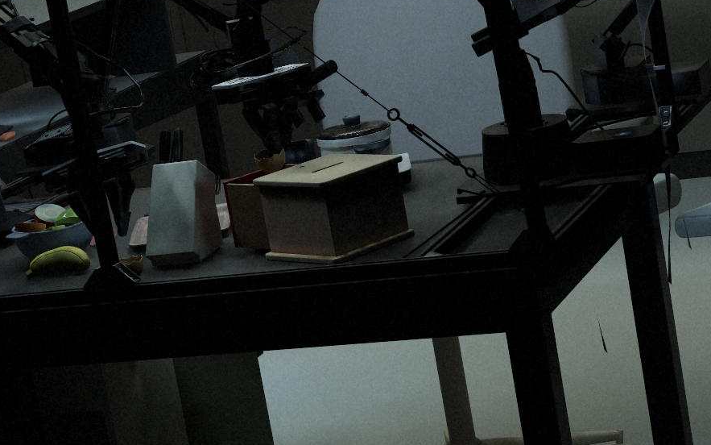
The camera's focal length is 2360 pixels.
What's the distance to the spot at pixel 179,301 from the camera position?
Roughly 3.11 m from the viewpoint.
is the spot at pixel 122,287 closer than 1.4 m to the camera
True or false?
false
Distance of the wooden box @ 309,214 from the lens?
Its depth is about 3.15 m.
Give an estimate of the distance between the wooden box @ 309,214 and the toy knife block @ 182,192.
About 0.24 m, straight-line.
